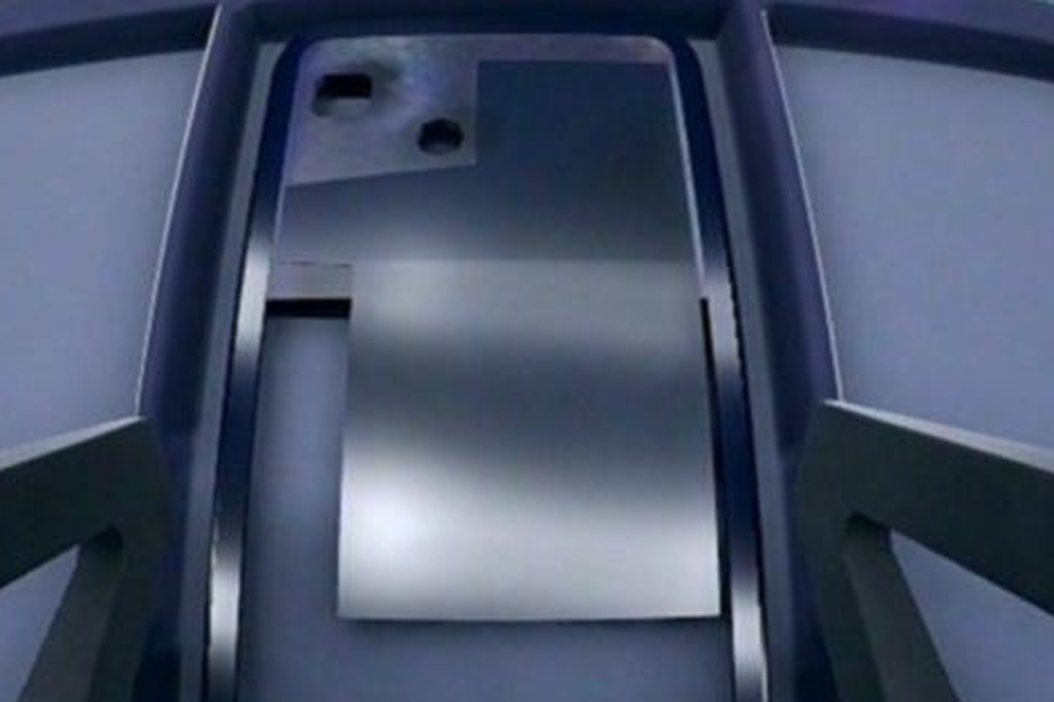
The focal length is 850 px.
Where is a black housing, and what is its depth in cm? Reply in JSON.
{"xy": [532, 330], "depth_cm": 11.3}
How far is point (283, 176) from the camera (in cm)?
12.3
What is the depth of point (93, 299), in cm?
12.4
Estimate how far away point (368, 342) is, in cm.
11.3
